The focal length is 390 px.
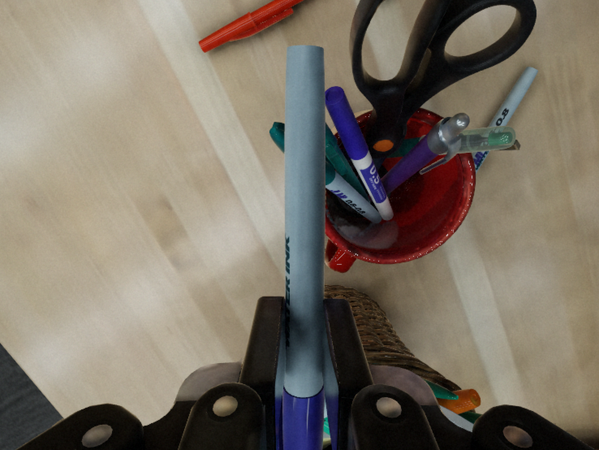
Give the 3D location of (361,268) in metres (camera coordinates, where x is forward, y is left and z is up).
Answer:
(0.324, -0.052, -0.036)

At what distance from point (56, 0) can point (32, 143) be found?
0.332ft

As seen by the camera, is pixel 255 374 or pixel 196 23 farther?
pixel 196 23

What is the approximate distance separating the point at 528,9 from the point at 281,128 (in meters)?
0.10

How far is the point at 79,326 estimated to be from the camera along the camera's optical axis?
1.126ft

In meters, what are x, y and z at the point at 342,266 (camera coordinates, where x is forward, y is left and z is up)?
(0.248, -0.027, -0.027)

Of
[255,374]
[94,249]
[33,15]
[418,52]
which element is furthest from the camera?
[94,249]

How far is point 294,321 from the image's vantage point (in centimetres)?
10.1

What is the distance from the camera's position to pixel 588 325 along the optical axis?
0.34 metres

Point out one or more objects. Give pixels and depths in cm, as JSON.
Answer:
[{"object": "purple retractable pen", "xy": [408, 166], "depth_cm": 21.1}, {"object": "red pen", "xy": [264, 14], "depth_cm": 25.2}, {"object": "purple capped white marker", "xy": [307, 173], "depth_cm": 9.0}, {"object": "black scissors", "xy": [388, 132], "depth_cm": 20.0}]

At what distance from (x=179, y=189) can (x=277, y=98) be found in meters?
0.10

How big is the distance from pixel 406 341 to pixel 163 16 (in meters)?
0.32

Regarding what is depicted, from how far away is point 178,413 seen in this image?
6.9 centimetres

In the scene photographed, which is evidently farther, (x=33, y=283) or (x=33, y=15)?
(x=33, y=283)

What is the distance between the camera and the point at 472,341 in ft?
1.14

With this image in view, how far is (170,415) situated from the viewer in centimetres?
6.8

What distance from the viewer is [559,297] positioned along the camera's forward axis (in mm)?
334

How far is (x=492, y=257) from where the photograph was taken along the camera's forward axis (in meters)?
0.32
